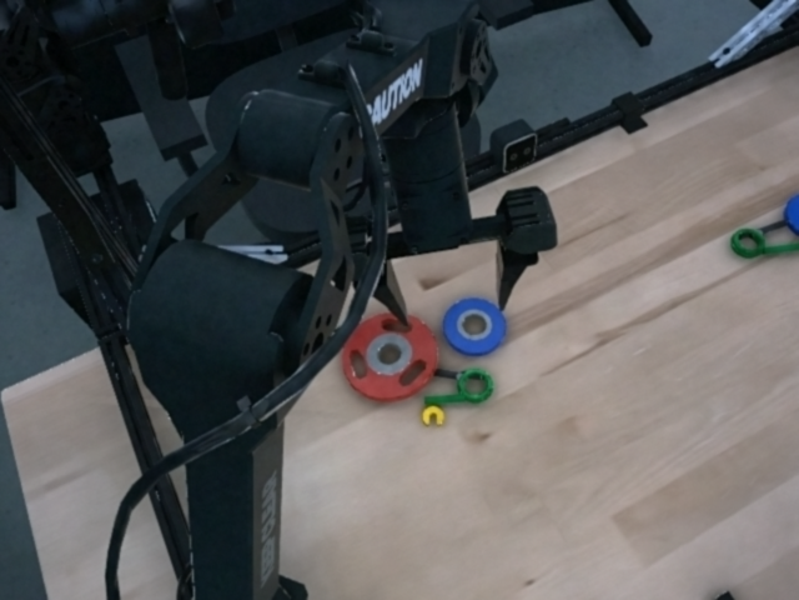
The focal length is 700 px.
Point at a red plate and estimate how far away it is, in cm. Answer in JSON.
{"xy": [378, 383], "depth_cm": 67.7}
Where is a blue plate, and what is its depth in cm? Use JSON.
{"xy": [472, 310], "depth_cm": 71.7}
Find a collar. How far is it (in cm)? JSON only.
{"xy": [475, 373], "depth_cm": 68.0}
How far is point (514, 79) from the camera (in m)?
2.050
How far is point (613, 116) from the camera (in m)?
0.824
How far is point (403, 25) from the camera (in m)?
0.411
